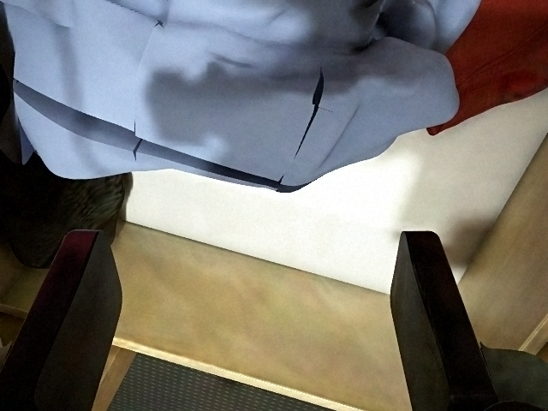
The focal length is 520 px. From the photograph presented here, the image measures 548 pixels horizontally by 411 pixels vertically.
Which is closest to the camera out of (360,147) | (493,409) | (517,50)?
(493,409)

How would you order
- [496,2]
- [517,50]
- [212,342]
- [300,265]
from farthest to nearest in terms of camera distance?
1. [300,265]
2. [212,342]
3. [517,50]
4. [496,2]

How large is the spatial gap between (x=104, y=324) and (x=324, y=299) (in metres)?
0.433

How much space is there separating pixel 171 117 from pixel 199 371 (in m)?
1.683

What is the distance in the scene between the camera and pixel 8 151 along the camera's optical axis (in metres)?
0.290

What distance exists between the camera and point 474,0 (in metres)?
0.245

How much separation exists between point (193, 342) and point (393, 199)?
0.218 meters

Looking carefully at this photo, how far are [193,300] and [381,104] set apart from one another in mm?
327

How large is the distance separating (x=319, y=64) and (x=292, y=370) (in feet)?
1.019

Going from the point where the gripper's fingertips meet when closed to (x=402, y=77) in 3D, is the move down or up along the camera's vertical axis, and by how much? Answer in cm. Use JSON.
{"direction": "up", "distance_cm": 6.0}

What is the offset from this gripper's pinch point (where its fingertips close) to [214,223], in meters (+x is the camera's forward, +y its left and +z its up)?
(0.420, 0.057, -0.008)

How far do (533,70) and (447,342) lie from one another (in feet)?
1.105

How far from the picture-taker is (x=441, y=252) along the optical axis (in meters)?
0.094

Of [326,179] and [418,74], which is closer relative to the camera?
[418,74]

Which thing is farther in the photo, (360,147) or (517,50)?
(517,50)

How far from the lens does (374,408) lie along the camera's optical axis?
1.429 ft

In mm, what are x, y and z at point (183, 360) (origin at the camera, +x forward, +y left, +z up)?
(445, 78, -133)

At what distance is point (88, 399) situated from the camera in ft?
0.302

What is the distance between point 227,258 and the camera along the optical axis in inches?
21.28

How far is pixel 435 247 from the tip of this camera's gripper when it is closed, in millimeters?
38

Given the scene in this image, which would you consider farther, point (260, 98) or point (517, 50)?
point (517, 50)

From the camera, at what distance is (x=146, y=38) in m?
0.219

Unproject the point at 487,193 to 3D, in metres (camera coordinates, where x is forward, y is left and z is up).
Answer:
(0.438, -0.181, 0.011)

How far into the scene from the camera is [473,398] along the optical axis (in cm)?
7.2

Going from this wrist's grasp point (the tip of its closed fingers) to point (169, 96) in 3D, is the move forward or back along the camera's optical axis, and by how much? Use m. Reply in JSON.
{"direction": "forward", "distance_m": 0.108}

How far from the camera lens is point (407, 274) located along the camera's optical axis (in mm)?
96

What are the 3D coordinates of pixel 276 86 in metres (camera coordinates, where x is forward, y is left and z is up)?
(0.204, -0.001, 0.047)
